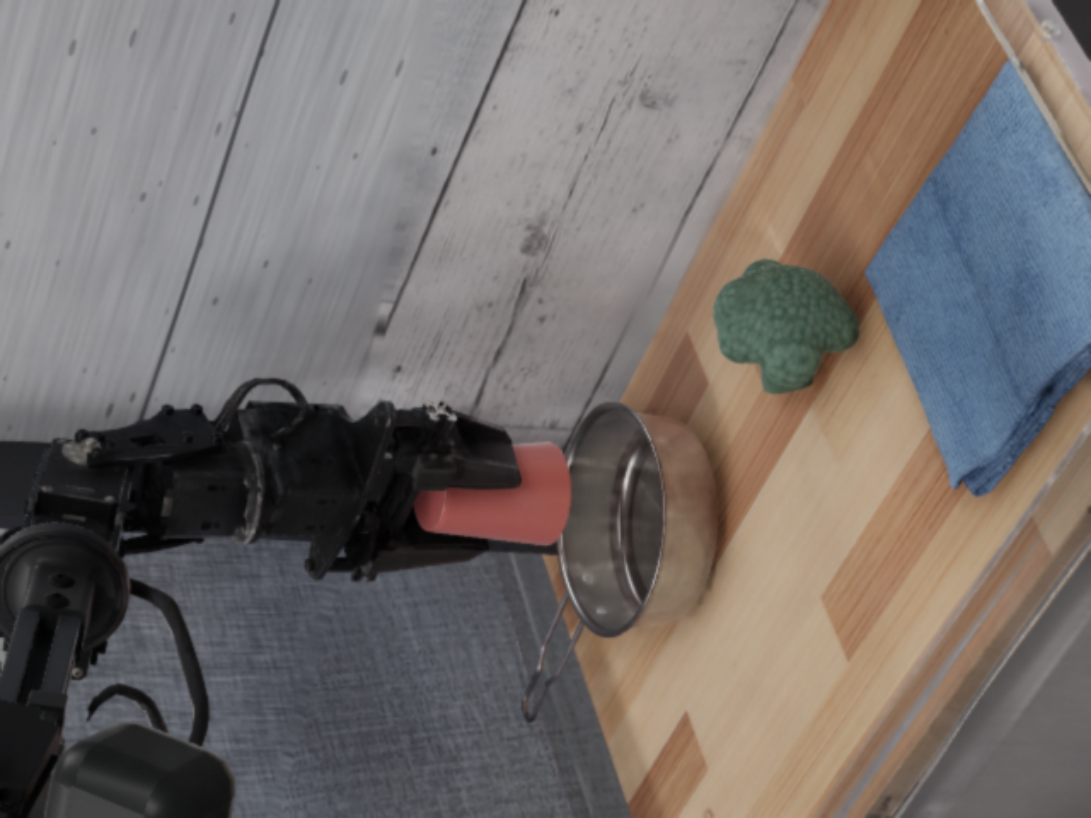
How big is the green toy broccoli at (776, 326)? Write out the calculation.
Real size ≈ 4.6 cm
Edge pixels: (737, 362), (828, 279)
Size in pixels = sqrt((828 - 737)^2 + (362 - 279)^2) = 123 px
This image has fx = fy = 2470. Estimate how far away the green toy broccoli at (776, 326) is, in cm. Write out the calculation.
Distance from the camera = focal length * real size / size in pixels = 2470 * 4.6 / 123 = 92.4 cm
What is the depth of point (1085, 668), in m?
0.883
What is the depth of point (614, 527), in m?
1.054
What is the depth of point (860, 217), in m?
0.900
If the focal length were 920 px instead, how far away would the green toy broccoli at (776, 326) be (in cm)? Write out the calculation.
Distance from the camera = focal length * real size / size in pixels = 920 * 4.6 / 123 = 34.4 cm
